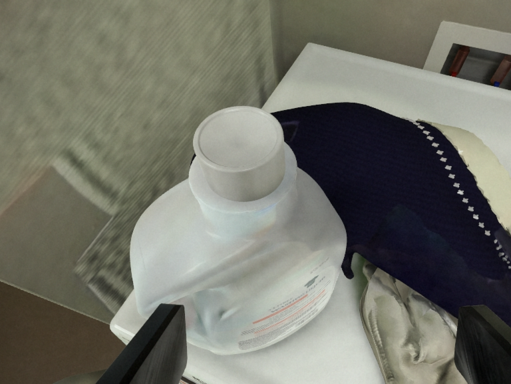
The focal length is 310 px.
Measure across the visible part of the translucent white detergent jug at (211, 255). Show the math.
True size ~ 15.0 cm
Opposite edges: (131, 268), (346, 234)
Size in pixels = sqrt((346 - 131)**2 + (268 - 234)**2) = 218 px
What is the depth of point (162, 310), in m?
0.090
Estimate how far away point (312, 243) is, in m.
0.204
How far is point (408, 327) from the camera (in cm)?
33.6
